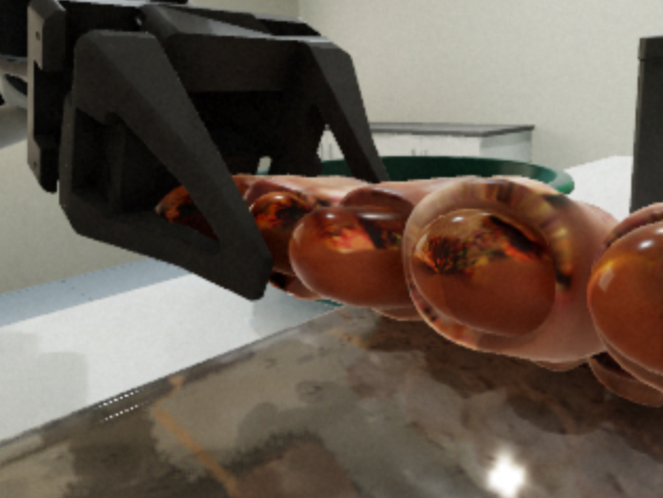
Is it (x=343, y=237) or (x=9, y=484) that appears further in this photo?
(x=9, y=484)

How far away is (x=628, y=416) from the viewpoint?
0.173 meters

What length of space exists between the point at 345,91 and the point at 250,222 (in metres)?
0.072

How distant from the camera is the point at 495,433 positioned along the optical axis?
0.554ft

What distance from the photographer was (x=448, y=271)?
9.6 centimetres

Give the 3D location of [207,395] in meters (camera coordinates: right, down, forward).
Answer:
(-0.042, 0.050, 0.198)

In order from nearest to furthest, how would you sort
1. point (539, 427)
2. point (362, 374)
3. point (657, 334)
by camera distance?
point (657, 334)
point (539, 427)
point (362, 374)

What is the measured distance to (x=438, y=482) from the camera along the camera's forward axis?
0.494 feet

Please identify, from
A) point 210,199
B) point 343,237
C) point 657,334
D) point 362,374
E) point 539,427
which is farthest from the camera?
point 362,374

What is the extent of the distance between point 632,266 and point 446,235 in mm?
32

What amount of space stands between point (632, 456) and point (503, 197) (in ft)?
0.351

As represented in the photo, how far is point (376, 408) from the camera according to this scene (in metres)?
0.185

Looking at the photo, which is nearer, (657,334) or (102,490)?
(657,334)

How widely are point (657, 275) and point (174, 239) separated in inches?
4.90

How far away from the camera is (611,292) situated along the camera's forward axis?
0.077 m

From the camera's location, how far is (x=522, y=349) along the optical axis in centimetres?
9.8

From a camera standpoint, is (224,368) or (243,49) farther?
(224,368)

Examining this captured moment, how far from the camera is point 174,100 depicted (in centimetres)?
14.7

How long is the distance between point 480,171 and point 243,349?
1.824 feet

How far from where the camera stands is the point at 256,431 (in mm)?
177

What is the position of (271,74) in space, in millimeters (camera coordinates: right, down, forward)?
(-21, -64, 194)

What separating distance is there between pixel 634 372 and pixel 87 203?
0.153 metres

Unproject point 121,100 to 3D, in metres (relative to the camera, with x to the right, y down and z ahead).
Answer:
(-0.055, -0.040, 0.145)
